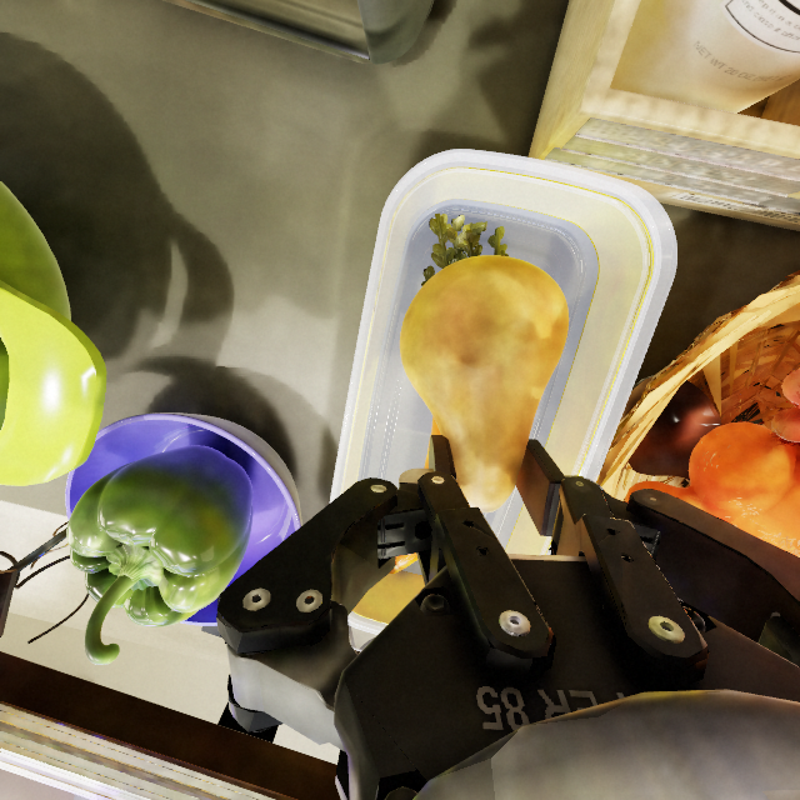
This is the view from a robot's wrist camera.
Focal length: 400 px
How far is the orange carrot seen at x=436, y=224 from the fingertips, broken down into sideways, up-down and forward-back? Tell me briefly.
You'd move 2 centimeters left, 10 centimeters up and 4 centimeters forward.

